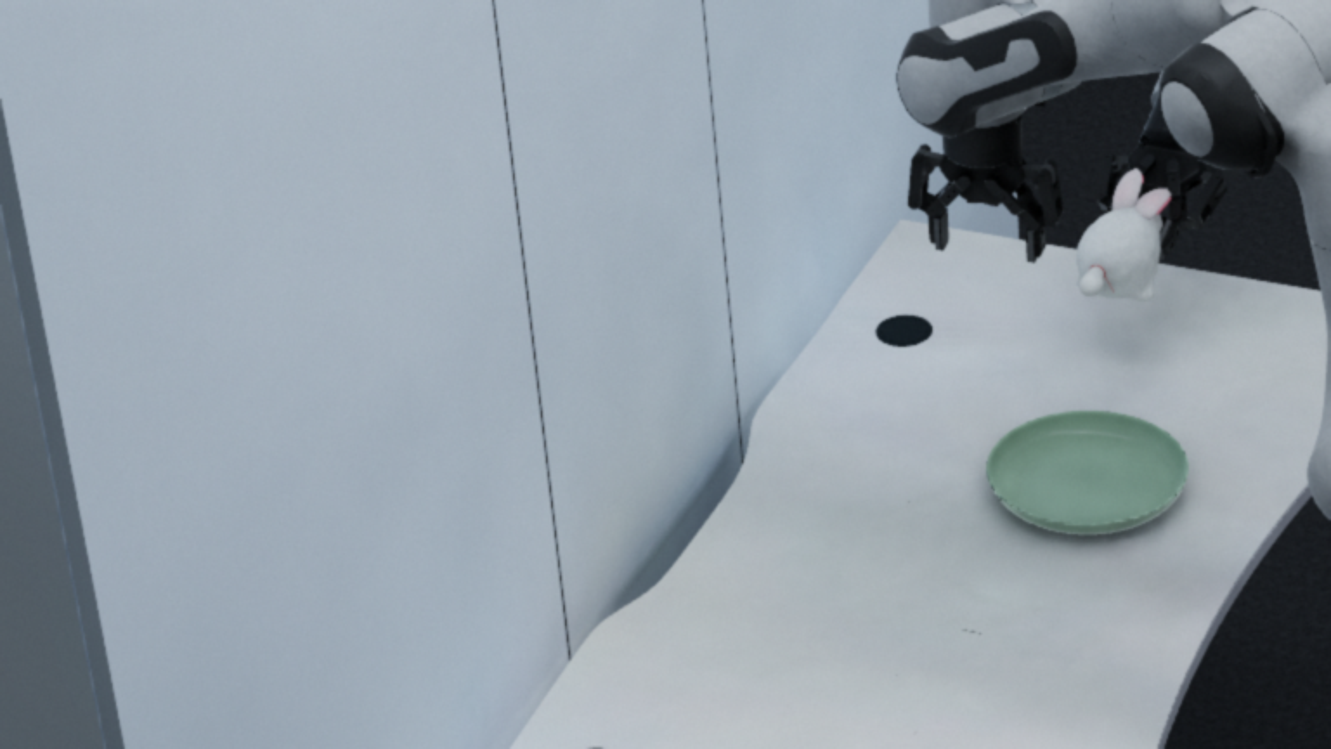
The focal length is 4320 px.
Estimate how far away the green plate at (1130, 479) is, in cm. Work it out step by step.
Physical span: about 20.1 cm
Edges: (986, 472), (1188, 472)
Span in pixels = 1188 - 986 = 202 px
Distance from the camera = focal length * physical span / span in pixels = 4320 * 20.1 / 202 = 429.9 cm
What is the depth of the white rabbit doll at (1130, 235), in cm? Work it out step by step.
Physical span: about 7.4 cm
Edges: (1088, 228), (1159, 240)
Span in pixels = sqrt((1159 - 1088)^2 + (240 - 228)^2) = 72 px
Distance from the camera = focal length * physical span / span in pixels = 4320 * 7.4 / 72 = 444.0 cm
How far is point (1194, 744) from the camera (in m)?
5.183
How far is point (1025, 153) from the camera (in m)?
6.360
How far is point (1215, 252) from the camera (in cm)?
609.3
